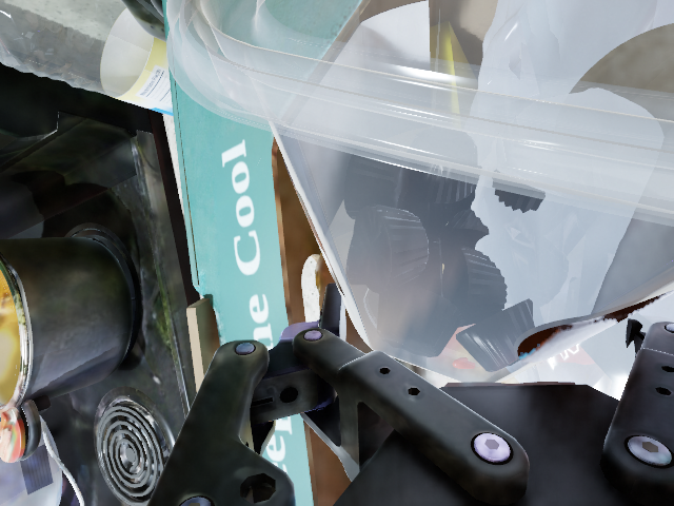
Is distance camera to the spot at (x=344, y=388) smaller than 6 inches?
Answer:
Yes
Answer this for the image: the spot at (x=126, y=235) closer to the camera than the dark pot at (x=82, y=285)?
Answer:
No
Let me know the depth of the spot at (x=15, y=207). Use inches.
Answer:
Approximately 27.4 inches
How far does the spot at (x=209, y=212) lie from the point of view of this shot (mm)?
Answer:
Approximately 175 millimeters
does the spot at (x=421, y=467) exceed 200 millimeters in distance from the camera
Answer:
No
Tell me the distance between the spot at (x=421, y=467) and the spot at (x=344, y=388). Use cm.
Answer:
Approximately 2.6 centimeters
